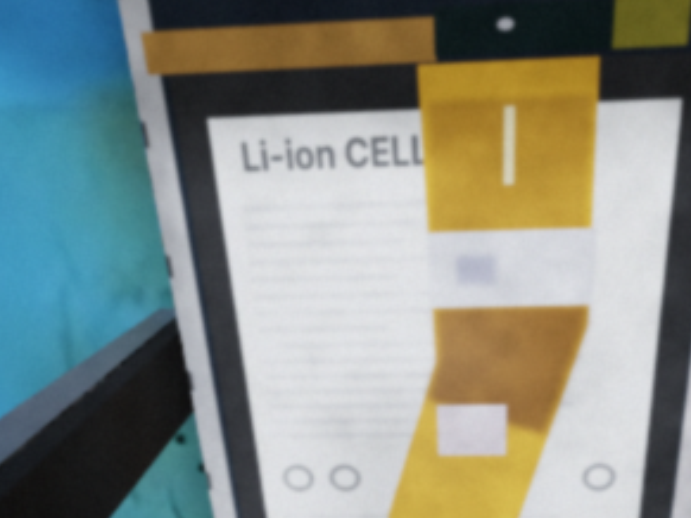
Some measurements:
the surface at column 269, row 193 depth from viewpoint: 7.0 centimetres
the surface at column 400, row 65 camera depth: 6.3 centimetres
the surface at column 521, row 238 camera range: 6.6 centimetres
